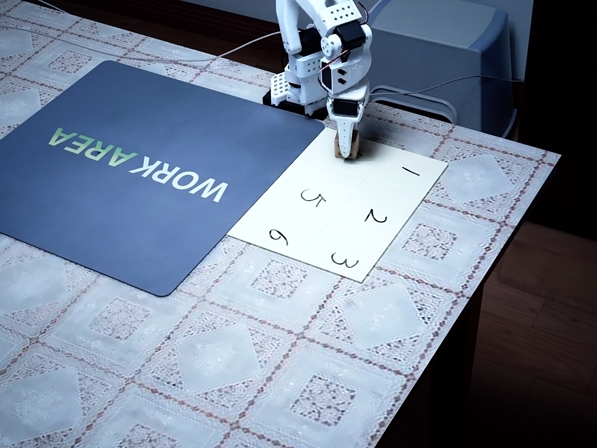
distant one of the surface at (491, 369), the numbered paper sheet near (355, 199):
the surface at (491, 369)
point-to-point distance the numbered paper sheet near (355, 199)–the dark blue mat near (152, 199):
0.3 meters
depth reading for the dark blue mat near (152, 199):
1.4 meters
